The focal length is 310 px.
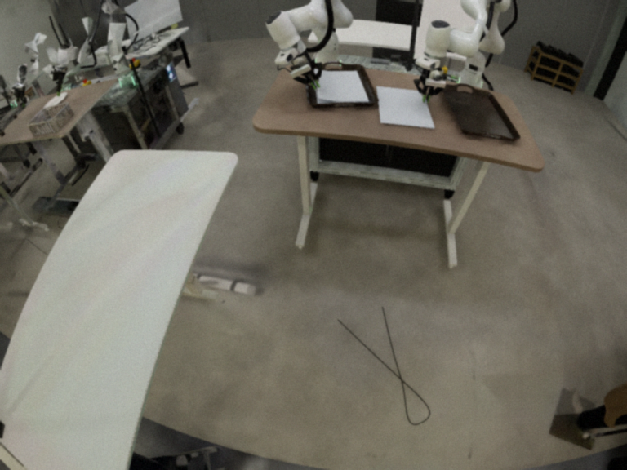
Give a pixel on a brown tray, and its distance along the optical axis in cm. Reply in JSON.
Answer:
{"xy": [494, 121], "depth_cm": 113.0}

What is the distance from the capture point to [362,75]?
1324 millimetres

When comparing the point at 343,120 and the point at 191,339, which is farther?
the point at 191,339

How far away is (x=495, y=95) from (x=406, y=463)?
1865 millimetres

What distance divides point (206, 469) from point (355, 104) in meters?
1.644

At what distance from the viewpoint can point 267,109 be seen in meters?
1.171

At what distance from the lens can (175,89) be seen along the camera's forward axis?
2401 mm

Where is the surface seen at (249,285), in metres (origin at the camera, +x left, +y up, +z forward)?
(0.367, -0.293, 1.746)

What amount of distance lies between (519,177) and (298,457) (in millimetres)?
2555

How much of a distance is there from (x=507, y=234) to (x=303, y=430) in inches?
69.99

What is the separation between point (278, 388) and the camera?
1414 millimetres

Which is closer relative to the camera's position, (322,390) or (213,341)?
(322,390)

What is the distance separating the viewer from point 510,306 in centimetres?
158.4

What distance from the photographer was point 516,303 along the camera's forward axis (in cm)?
159.2

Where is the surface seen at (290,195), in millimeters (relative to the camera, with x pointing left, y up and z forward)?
(160, 272, 2125)

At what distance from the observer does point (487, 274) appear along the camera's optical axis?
1716mm

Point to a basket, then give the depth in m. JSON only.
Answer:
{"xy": [57, 122], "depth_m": 1.301}

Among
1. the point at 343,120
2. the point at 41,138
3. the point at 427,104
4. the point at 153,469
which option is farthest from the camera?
the point at 41,138

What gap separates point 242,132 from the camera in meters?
2.572
